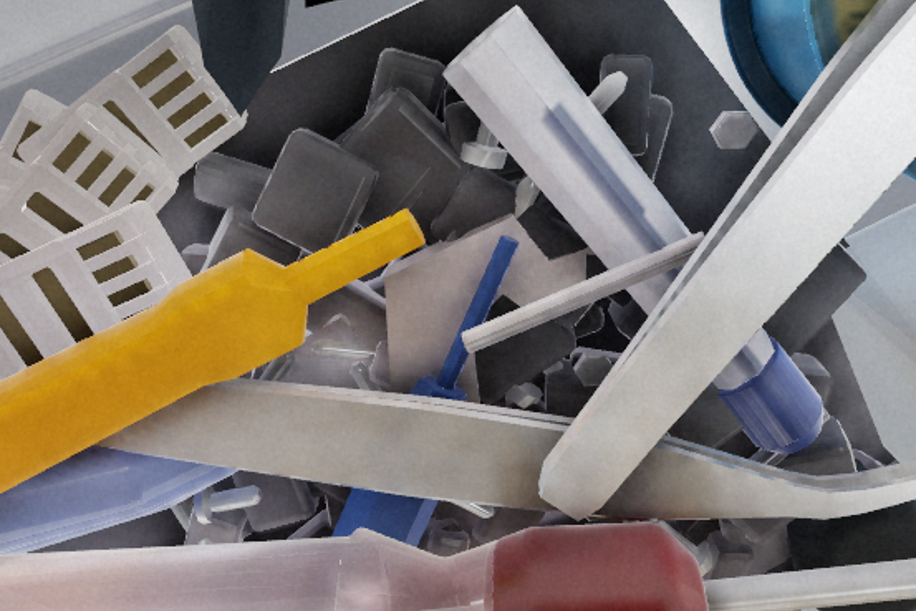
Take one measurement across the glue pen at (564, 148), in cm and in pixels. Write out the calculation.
True span ≈ 2.5 cm
Edge pixels: (477, 36), (647, 254)
Span in pixels = √((647 - 477)² + (254 - 36)²) = 276 px
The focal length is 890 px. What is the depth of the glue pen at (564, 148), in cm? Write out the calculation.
Distance = focal length · true span / span in pixels = 890 · 2.5 / 276 = 8.1 cm
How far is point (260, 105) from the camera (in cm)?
9.3
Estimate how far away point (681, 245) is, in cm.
8.1
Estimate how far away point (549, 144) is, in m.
0.079
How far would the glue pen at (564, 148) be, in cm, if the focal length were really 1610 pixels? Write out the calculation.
Distance = focal length · true span / span in pixels = 1610 · 2.5 / 276 = 14.6 cm
